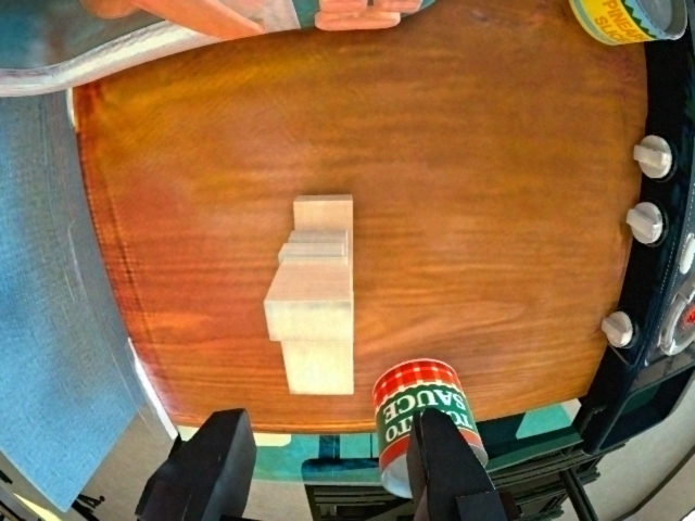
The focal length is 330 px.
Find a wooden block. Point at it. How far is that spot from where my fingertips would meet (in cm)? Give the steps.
Where the fingertips would meet: at (329, 425), depth ≈ 9.9 cm
Wooden block: at (305, 300), depth ≈ 10.6 cm
Forward = object depth − fingertip depth = 10.6 − 9.9 = 0.7 cm
Right of the fingertips ≈ -0.8 cm
Down from the fingertips ≈ -4.1 cm
Straight-line distance = √(forward² + right² + down²) = √(0.7² + (-0.8)² + (-4.1)²) = 4.2 cm
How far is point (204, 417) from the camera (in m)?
0.255
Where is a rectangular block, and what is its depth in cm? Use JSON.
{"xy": [297, 236], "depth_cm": 16.3}
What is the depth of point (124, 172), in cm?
16.9
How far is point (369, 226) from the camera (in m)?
0.187
